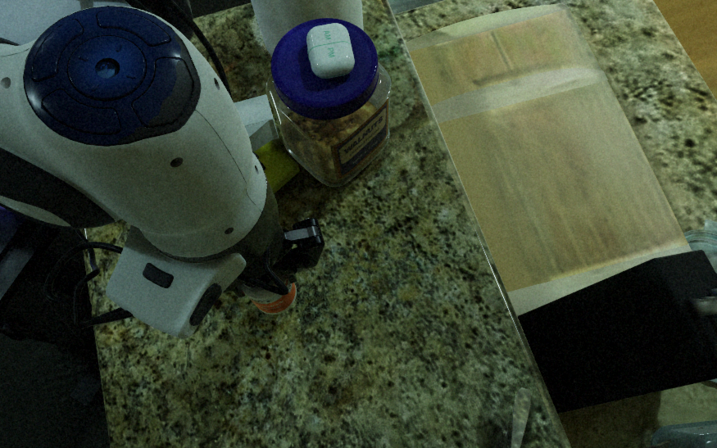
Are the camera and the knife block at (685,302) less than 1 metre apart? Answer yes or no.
yes
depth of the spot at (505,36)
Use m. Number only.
0.879
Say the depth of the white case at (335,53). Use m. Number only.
0.531
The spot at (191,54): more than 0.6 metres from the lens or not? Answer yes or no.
no
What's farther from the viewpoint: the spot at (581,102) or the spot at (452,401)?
spot at (581,102)
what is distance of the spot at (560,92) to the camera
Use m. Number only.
0.839
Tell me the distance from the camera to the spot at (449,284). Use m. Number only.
0.644
